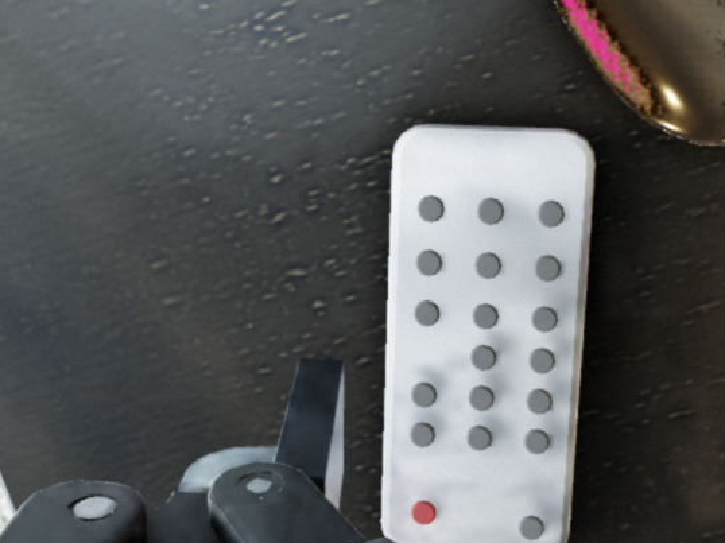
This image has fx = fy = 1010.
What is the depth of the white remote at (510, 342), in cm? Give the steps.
Actual size ≈ 4.4 cm
Endpoints: (386, 337), (582, 345)
Apparent size = √((582 − 386)² + (345 − 337)²) = 196 px
Depth = focal length × actual size ÷ apparent size = 1010 × 4.4 ÷ 196 = 22.7 cm
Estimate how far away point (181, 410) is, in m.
0.25
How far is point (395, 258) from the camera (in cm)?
22.4
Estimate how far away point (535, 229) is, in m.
0.22
